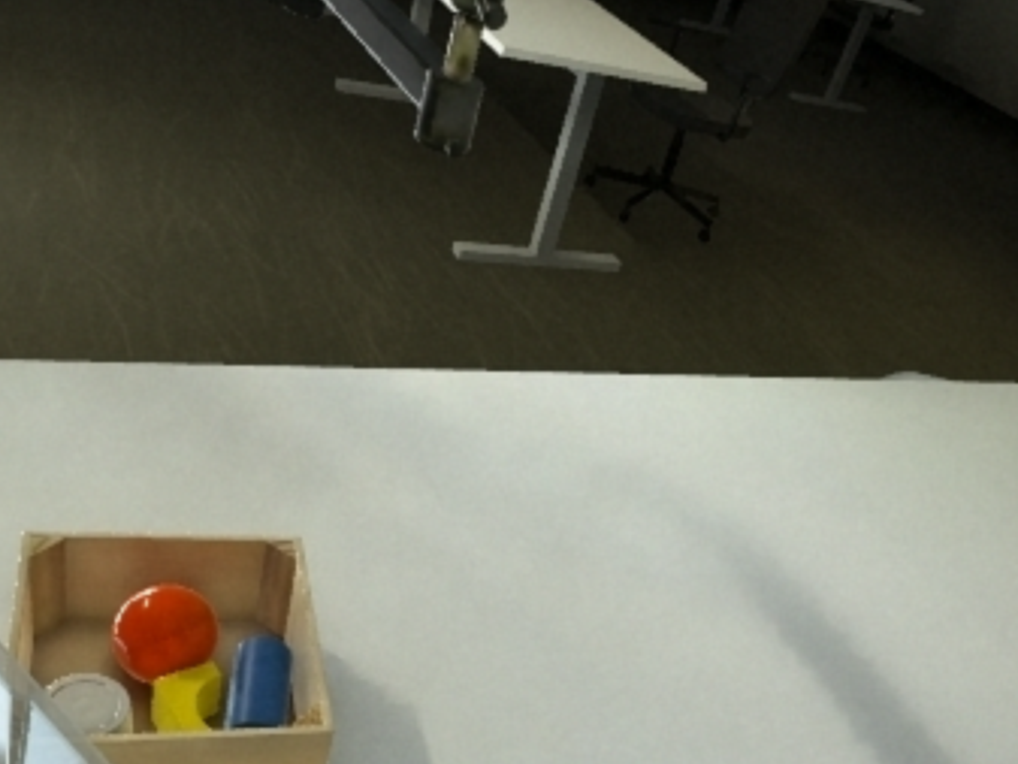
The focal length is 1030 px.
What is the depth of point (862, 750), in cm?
62.2
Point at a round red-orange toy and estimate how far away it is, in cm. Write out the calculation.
Position in the image: (167, 626)
Opposite edges: (150, 588), (178, 672)
Size in pixels = sqrt((178 - 150)^2 + (672 - 588)^2) = 89 px
Physical size ≈ 4.3 cm
Distance from the camera = focal length * physical size / size in pixels = 1030 * 4.3 / 89 = 49.8 cm
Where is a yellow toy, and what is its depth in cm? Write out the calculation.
Position in the image: (182, 708)
Opposite edges: (154, 699), (219, 695)
Size in pixels = sqrt((219 - 154)^2 + (699 - 695)^2) = 65 px
Physical size ≈ 3.2 cm
Distance from the camera = focal length * physical size / size in pixels = 1030 * 3.2 / 65 = 50.7 cm
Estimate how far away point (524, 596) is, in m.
0.649
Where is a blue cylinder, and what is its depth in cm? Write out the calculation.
Position in the image: (258, 668)
Opposite edges: (229, 682), (289, 686)
Size in pixels = sqrt((289 - 229)^2 + (686 - 682)^2) = 60 px
Physical size ≈ 2.9 cm
Distance from the camera = focal length * physical size / size in pixels = 1030 * 2.9 / 60 = 49.8 cm
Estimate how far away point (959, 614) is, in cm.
76.5
